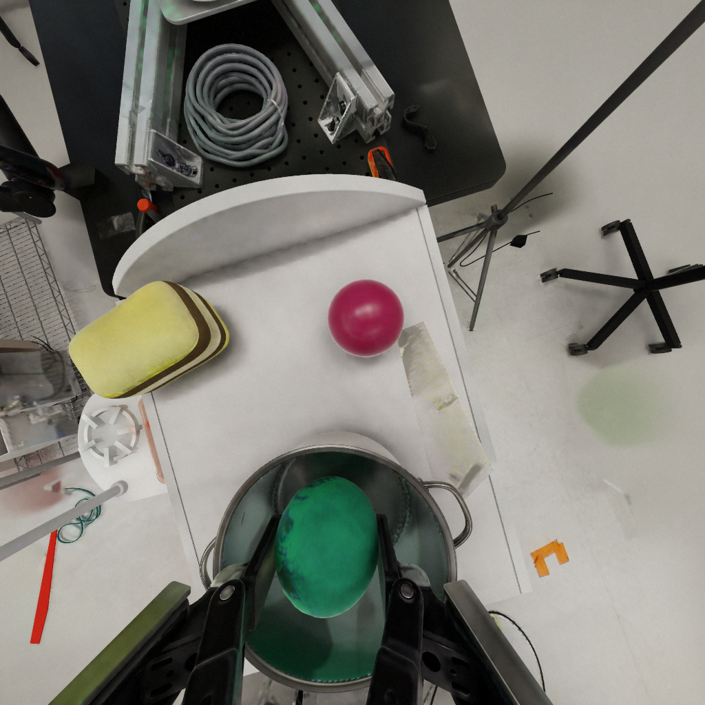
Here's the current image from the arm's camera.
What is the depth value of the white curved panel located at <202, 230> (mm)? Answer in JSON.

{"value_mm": 125}

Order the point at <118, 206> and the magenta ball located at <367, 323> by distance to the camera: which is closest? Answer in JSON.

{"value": "magenta ball located at <367, 323>"}

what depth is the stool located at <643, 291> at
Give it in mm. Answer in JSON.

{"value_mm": 843}

